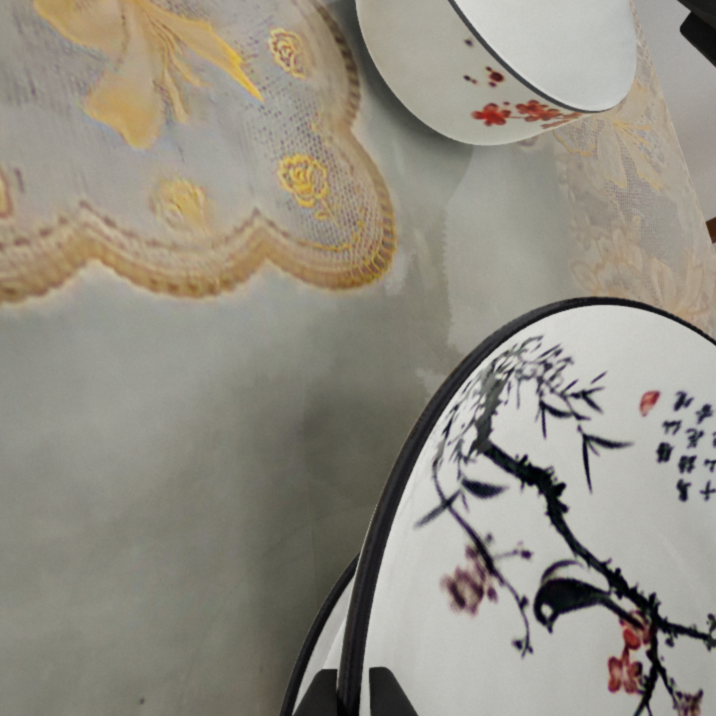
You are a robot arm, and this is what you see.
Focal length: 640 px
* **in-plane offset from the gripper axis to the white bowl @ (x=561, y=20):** 10.2 cm to the right, 14.5 cm up
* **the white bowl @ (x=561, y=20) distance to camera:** 30.0 cm
